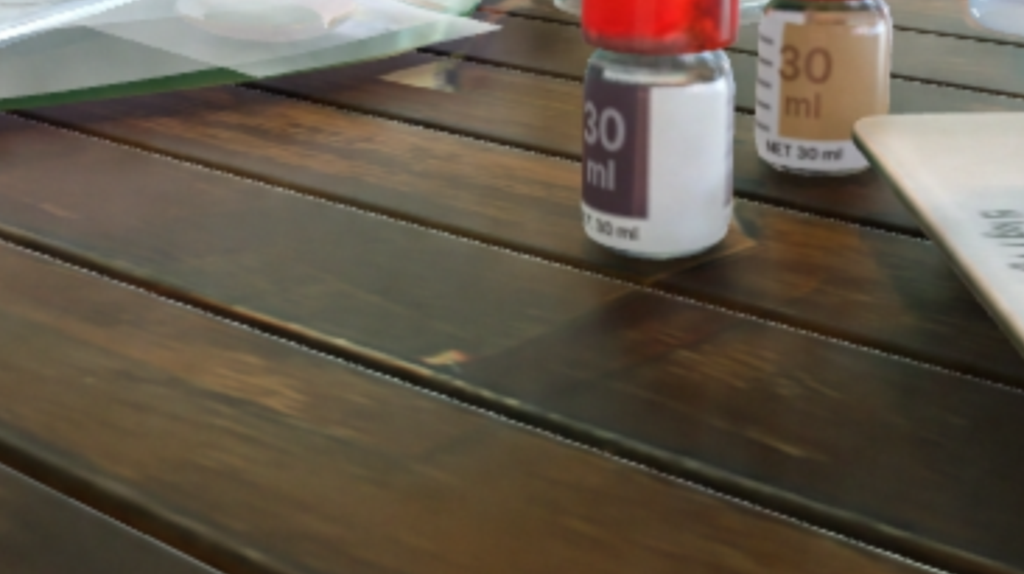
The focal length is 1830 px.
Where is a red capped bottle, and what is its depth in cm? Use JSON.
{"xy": [684, 147], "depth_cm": 29.5}
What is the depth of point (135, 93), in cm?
40.4
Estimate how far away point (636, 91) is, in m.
0.293
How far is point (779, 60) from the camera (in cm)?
34.5
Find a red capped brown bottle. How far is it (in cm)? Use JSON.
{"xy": [849, 49], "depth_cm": 34.0}
